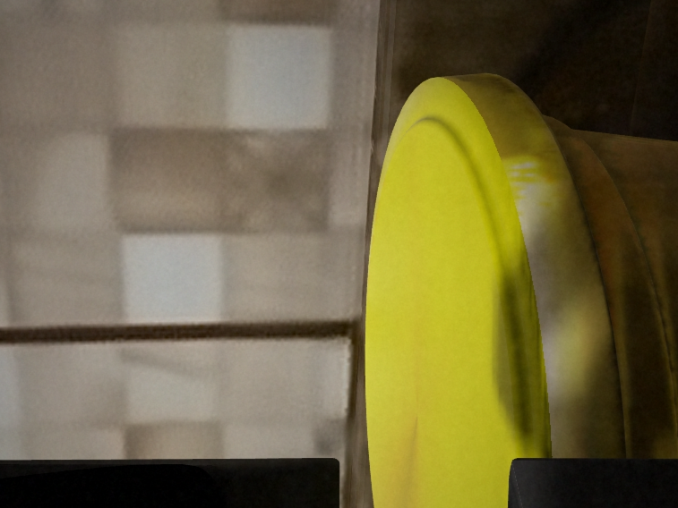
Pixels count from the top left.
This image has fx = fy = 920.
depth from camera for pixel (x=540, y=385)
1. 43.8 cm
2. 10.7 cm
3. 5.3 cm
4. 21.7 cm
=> 2.
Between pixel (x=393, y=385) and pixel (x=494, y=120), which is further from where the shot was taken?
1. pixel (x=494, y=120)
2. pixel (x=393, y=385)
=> 2.
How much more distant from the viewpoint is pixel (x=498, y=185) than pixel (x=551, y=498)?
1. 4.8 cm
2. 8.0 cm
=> 1.
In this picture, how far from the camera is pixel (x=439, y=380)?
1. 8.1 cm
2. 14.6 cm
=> 2.
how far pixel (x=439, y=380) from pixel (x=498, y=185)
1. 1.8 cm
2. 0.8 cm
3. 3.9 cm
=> 3.
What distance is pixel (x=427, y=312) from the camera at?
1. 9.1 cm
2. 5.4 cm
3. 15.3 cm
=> 3.
